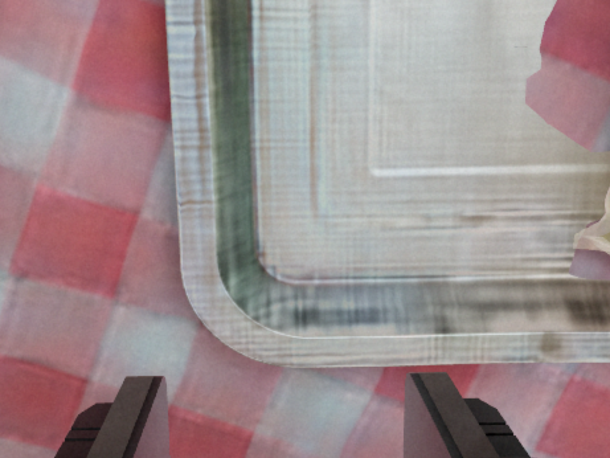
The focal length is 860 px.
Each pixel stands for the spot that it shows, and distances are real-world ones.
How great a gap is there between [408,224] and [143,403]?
5.81 inches

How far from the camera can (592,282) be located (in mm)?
276

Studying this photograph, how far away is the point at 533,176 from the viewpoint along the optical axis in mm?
265

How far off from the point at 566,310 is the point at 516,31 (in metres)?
0.087

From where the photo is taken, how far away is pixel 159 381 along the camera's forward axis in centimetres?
14.7

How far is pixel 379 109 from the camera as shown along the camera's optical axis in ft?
0.848

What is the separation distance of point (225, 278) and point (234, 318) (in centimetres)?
1.3

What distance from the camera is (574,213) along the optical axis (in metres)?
0.270

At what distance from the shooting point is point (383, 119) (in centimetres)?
25.9

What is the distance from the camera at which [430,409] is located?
13.5 centimetres

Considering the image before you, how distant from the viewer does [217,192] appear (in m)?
0.249

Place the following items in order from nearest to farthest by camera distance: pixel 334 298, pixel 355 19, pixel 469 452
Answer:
pixel 469 452 → pixel 355 19 → pixel 334 298

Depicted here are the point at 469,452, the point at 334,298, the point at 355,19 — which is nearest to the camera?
the point at 469,452

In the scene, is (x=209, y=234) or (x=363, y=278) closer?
(x=209, y=234)

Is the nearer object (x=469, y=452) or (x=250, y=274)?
(x=469, y=452)

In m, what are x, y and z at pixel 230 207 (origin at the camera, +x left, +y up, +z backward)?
(0.022, 0.007, -0.256)

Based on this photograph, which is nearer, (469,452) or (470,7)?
(469,452)

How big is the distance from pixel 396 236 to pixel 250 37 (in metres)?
0.076

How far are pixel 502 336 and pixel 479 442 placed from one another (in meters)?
0.146

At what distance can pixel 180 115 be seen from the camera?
0.241 m

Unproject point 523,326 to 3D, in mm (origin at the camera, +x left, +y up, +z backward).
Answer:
(-67, -30, -266)

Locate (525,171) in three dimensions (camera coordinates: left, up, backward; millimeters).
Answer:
(-67, 17, -265)

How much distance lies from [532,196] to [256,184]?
8.5 cm
